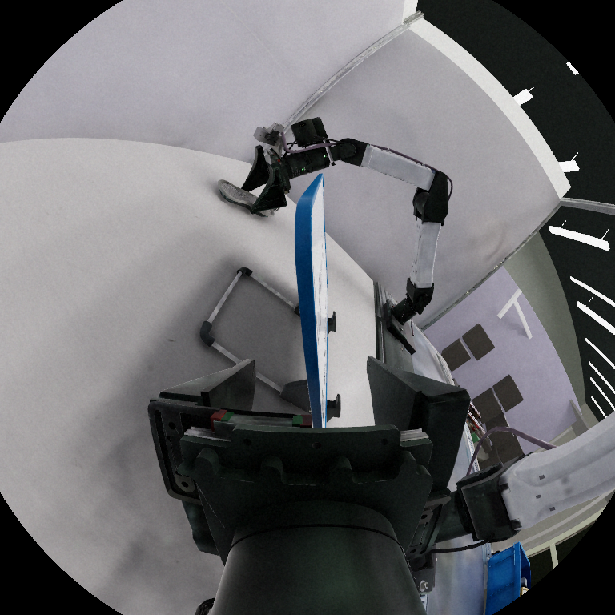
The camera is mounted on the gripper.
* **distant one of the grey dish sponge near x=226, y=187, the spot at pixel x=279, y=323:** The grey dish sponge near x=226, y=187.
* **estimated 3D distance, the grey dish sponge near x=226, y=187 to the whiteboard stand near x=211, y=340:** 39 cm.
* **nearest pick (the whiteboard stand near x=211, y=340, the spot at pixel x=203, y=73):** The whiteboard stand near x=211, y=340.
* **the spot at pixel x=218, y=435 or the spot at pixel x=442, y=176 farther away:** The spot at pixel x=442, y=176.
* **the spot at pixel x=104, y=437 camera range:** 10 cm.
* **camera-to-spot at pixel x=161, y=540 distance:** 8 cm.
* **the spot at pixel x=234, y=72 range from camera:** 41 cm.
